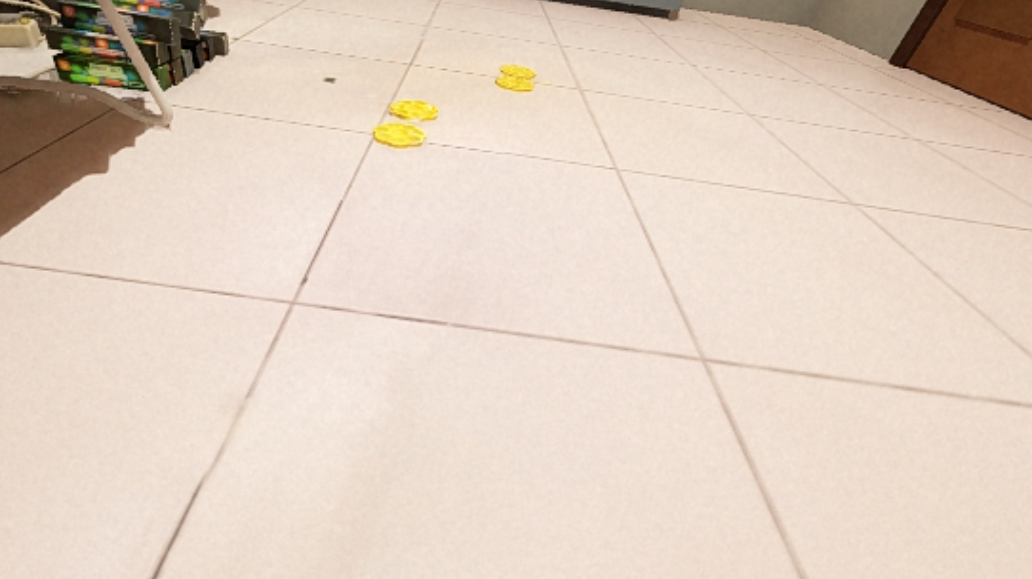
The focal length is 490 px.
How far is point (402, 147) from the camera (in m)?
0.797
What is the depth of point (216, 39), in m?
1.036
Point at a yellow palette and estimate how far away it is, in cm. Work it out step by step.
Pixel: (404, 134)
Opposite edges: (373, 135), (426, 135)
Size in pixels = 426 - 373 = 53 px
Physical size ~ 9.1 cm
Depth = focal length * physical size / size in pixels = 490 * 9.1 / 53 = 84.1 cm
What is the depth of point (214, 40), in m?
1.038
